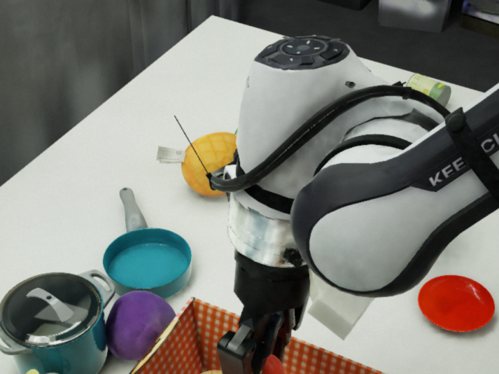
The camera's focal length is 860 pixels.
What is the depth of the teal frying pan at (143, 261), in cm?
114.3
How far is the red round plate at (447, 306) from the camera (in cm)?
105.2
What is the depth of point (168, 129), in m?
1.358
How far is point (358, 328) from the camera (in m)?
1.048
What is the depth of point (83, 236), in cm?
117.0
